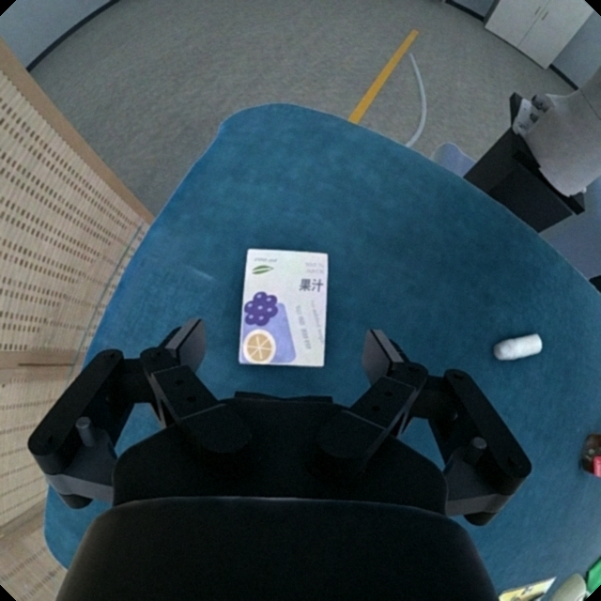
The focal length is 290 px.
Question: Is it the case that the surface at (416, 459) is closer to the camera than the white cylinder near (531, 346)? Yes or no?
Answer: yes

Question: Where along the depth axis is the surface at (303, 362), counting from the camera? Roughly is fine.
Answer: The surface at (303, 362) sits about 20 centimeters away.

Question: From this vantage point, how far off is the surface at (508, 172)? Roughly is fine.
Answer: The depth is 34 centimeters.

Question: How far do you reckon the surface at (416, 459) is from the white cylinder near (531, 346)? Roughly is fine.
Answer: Somewhere around 29 centimeters.

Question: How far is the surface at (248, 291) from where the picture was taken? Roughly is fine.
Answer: Depth: 21 centimeters.

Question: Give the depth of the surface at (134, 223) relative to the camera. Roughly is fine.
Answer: It's roughly 72 centimeters from the lens.

